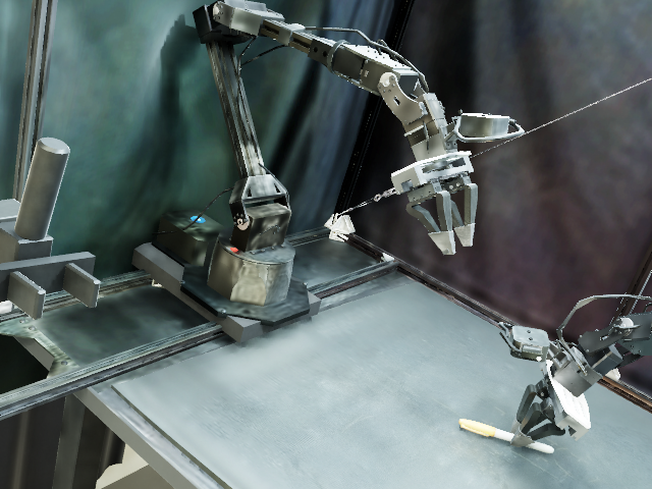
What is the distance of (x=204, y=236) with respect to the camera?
1.15 meters

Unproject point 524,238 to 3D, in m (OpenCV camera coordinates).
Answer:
(0.367, -0.010, 1.315)

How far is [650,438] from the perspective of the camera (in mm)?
1128

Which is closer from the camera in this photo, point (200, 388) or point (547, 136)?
point (200, 388)

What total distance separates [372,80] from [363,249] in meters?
0.63

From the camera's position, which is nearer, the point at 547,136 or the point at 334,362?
the point at 334,362

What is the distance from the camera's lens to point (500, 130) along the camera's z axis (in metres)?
0.84

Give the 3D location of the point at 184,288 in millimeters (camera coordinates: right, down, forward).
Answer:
(-215, 67, 1080)

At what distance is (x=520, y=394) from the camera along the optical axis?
3.753 feet

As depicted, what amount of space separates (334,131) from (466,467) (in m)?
0.70

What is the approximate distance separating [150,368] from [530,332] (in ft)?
1.69

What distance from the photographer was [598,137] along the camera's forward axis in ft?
3.96

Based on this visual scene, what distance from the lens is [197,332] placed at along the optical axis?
1.03m

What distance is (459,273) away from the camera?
1407mm

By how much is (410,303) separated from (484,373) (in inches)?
8.75

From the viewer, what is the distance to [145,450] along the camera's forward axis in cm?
82.6

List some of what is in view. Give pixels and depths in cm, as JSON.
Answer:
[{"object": "pen cap", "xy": [483, 429], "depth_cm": 100.7}]

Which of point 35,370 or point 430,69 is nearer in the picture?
point 35,370
